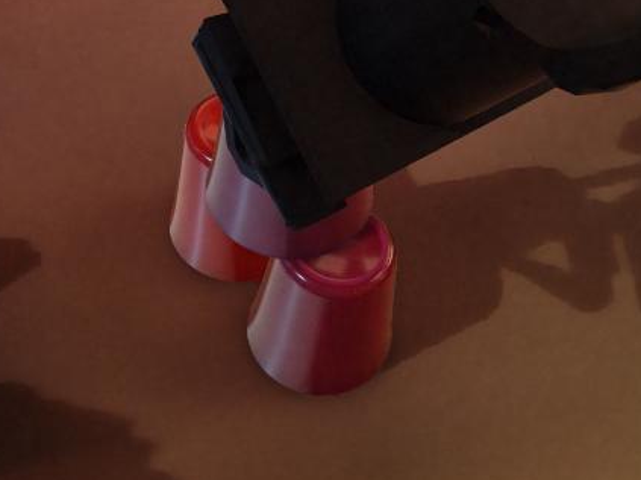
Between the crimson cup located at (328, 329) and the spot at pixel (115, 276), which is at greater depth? The spot at pixel (115, 276) lies farther out.
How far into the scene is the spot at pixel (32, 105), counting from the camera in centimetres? Approximately 49.4 centimeters.
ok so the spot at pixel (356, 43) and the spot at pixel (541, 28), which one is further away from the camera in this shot The farther one is the spot at pixel (356, 43).
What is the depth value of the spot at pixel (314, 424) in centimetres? It's roughly 39.8 centimeters from the lens.
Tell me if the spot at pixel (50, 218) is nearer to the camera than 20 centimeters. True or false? False.
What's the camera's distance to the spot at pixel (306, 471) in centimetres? 38.4 centimeters, roughly.
